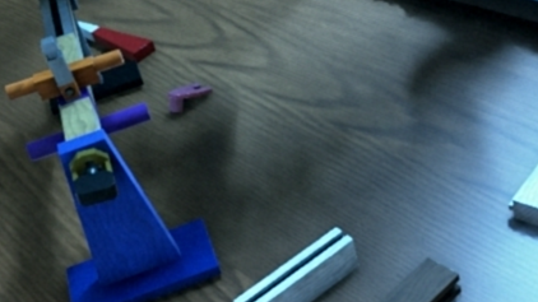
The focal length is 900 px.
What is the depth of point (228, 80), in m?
0.939
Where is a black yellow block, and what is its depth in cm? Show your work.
Position in the image: (96, 194)
Edge pixels: (86, 150), (99, 203)
Span in pixels = √((99 − 86)² + (203 − 150)²) = 55 px
Physical span ≈ 4.1 cm
Depth = focal length × physical span ÷ span in pixels = 900 × 4.1 ÷ 55 = 67.1 cm
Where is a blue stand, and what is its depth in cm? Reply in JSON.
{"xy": [116, 270], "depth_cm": 72.1}
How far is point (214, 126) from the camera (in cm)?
88.3
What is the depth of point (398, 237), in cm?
72.2
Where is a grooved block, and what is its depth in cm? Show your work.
Position in the image: (338, 250)
Edge pixels: (284, 265), (311, 300)
Span in pixels = √((311 − 284)² + (300 − 265)²) = 44 px
Physical span ≈ 3.4 cm
Depth = focal length × physical span ÷ span in pixels = 900 × 3.4 ÷ 44 = 69.5 cm
